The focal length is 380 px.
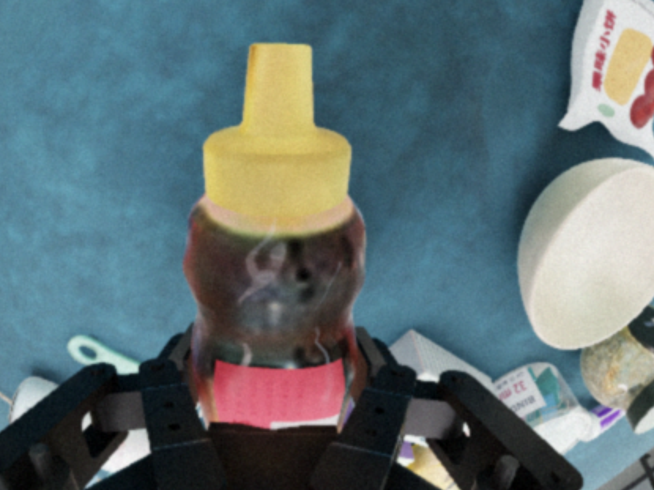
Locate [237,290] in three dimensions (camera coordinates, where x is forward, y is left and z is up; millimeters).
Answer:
(92, 23, -11)

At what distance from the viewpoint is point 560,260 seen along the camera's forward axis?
21.9 centimetres

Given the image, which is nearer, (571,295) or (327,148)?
(327,148)

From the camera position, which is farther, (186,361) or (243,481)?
(186,361)

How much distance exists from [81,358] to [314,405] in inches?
8.66

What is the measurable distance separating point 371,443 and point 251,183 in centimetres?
6.1

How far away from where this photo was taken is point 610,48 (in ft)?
0.451

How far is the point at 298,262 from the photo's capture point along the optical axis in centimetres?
9.0

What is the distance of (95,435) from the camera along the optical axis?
0.089m

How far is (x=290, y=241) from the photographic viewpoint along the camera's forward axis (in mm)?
88

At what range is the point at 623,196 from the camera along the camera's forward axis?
18.5 cm

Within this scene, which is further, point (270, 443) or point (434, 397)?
point (434, 397)

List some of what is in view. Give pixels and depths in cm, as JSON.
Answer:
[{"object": "beige bowl", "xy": [621, 262], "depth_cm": 20.1}, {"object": "honey bottle", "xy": [293, 341], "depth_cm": 10.3}, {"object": "white snack packet", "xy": [612, 52], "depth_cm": 13.9}]

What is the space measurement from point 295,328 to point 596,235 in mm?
222

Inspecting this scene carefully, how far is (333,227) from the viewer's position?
9.3cm

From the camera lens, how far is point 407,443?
274 millimetres

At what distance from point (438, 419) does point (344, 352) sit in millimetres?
37

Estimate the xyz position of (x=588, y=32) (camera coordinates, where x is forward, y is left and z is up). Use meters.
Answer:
(0.137, -0.130, 0.108)
